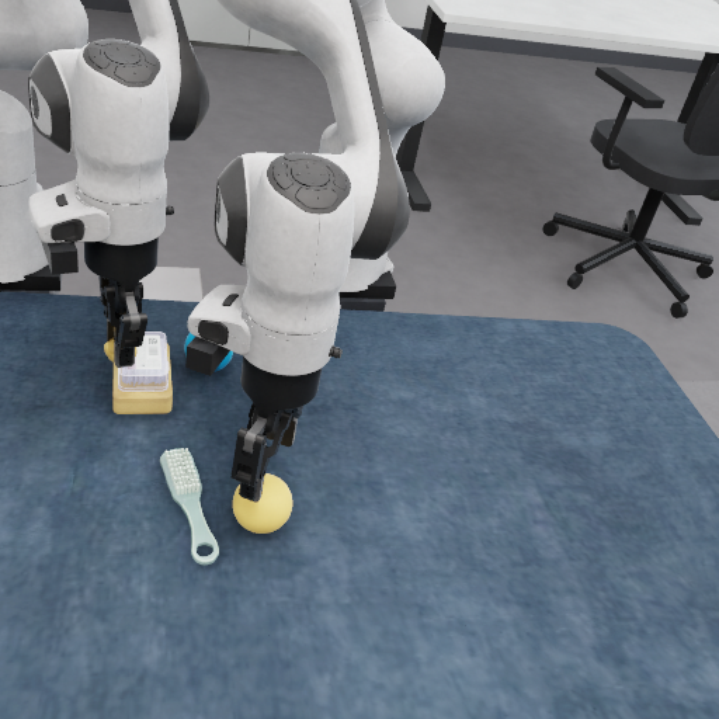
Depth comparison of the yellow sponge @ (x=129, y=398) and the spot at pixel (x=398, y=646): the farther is the yellow sponge @ (x=129, y=398).
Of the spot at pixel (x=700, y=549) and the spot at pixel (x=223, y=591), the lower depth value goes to the spot at pixel (x=223, y=591).
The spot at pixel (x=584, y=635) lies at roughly 0.89 meters from the camera.
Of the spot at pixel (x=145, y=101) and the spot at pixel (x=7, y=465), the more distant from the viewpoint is the spot at pixel (x=7, y=465).
